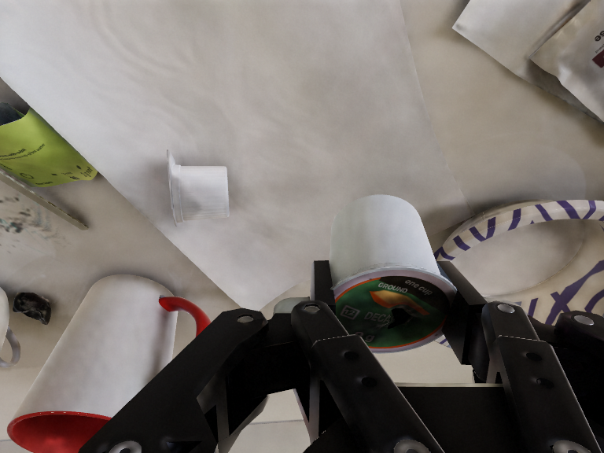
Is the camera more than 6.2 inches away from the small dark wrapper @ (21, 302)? yes
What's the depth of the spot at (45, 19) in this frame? 7.2 inches
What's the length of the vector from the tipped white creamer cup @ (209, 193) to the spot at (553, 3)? 7.2 inches
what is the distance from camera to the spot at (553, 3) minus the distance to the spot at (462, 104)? -1.4 inches
